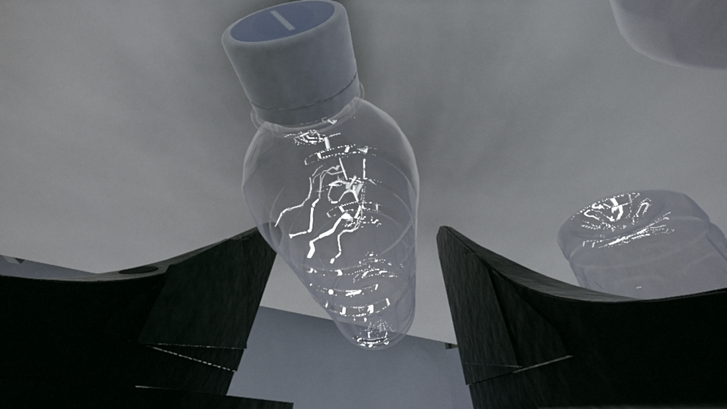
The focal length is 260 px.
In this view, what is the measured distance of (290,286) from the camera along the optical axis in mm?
289

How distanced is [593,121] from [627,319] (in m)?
0.11

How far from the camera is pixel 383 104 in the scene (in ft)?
0.37

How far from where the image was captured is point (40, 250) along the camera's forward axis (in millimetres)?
243

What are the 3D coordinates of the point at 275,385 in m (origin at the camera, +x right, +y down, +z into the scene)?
(-0.124, 0.254, 0.371)

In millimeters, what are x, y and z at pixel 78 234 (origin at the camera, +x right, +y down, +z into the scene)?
(-233, 25, 216)

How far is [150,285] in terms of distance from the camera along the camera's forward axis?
68mm

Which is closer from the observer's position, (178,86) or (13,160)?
(178,86)

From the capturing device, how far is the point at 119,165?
15.0 centimetres

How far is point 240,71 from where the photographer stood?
2.38 inches

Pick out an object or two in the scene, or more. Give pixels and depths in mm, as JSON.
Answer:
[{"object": "clear plastic bottle", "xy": [368, 204], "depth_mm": 75}]

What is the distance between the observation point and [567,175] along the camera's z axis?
0.463 feet

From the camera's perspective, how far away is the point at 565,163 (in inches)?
5.32

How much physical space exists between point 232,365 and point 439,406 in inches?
20.33

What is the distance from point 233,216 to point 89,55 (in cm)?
10.7

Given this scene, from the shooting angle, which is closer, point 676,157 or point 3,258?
point 676,157

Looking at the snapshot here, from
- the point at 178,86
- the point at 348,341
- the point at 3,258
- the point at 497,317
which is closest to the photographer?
the point at 497,317

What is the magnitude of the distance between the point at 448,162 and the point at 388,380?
0.46 m
